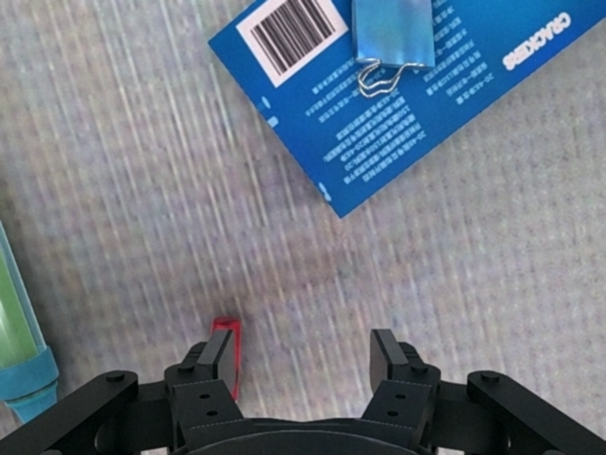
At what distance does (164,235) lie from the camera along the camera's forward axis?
0.994 ft

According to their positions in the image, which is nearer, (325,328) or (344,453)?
(344,453)

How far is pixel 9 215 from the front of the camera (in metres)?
0.30

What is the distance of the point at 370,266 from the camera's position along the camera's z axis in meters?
0.31

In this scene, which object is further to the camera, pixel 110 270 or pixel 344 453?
pixel 110 270

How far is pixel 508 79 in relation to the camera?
0.23 m

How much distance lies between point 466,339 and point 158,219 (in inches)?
7.29

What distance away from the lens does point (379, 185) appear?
0.24 meters

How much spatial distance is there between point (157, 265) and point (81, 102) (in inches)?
3.77

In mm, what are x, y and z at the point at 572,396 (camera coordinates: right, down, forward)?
(156, 98, 318)

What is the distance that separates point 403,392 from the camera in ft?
0.42

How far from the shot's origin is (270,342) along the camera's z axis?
31.3 cm

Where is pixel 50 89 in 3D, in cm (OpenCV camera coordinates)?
(-13.3, -7.3, 29.0)

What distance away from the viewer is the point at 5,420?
32.0 cm

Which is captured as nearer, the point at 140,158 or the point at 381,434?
the point at 381,434

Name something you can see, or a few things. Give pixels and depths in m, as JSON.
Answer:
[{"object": "blue binder clip", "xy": [409, 43], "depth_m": 0.226}]

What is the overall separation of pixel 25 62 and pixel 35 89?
15 millimetres

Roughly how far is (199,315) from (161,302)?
2.2 cm
